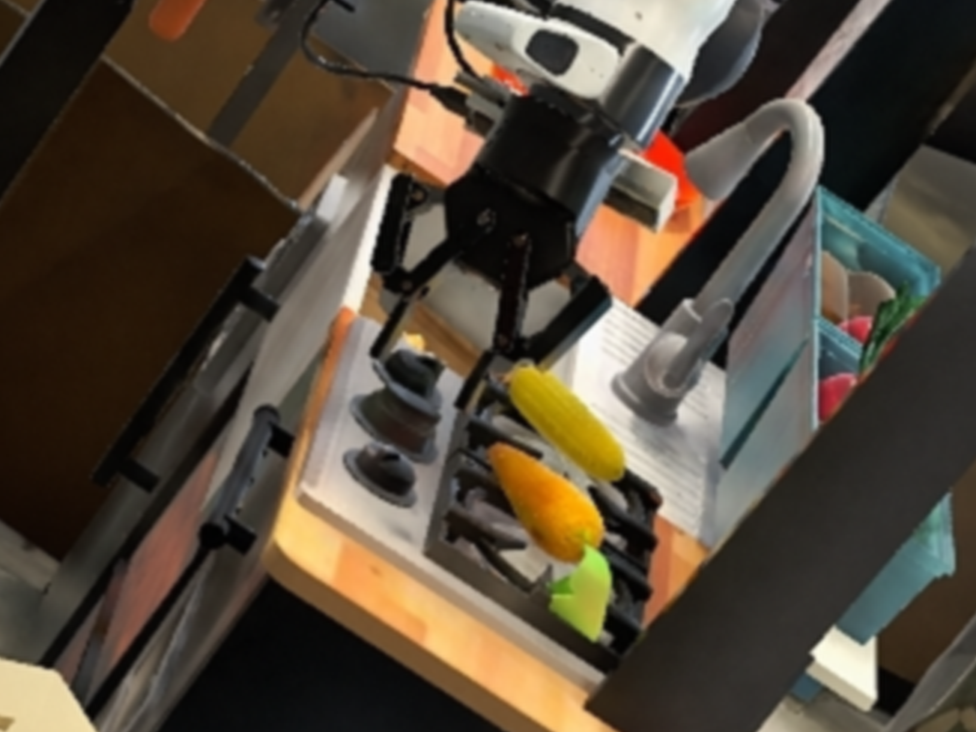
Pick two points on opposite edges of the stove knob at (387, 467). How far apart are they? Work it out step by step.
True size ≈ 3.5 cm
Edges: (361, 450), (414, 486)
Size in the image = √((414 − 361)² + (486 − 450)²) = 64 px
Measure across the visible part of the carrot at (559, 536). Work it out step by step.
True size ≈ 4.0 cm
Edges: (537, 546), (602, 518)
Size in the image = √((602 − 537)² + (546 − 518)²) = 71 px
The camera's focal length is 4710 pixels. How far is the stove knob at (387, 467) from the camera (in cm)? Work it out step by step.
Depth = focal length × true size ÷ size in the image = 4710 × 3.5 ÷ 64 = 257.6 cm
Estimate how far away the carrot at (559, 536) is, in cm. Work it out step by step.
Depth = focal length × true size ÷ size in the image = 4710 × 4.0 ÷ 71 = 265.4 cm
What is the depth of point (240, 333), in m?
3.365
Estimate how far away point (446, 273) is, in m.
2.658
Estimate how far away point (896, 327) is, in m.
2.771
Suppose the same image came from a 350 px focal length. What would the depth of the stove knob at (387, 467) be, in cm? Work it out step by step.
Depth = focal length × true size ÷ size in the image = 350 × 3.5 ÷ 64 = 19.1 cm
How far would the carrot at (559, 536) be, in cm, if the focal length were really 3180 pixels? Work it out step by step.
Depth = focal length × true size ÷ size in the image = 3180 × 4.0 ÷ 71 = 179.2 cm
